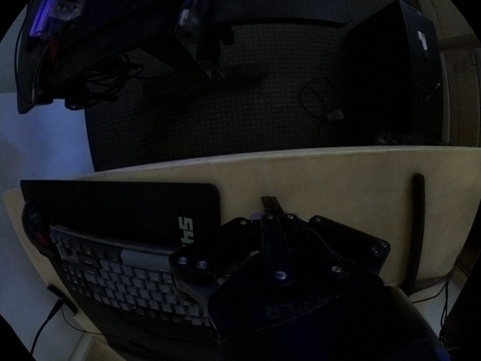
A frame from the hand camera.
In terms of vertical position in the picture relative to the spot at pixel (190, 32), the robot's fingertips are further down.
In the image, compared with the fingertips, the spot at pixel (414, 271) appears lower.
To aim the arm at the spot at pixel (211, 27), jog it 5.5cm to the left and 18.9cm up.
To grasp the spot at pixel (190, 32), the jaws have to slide left.
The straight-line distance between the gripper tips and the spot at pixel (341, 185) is 8.8cm.
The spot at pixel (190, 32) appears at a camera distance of 13.0cm.
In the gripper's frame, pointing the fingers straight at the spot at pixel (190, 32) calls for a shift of 6.9cm to the left and 16.0cm up.
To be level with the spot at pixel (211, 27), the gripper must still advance 6.1cm.
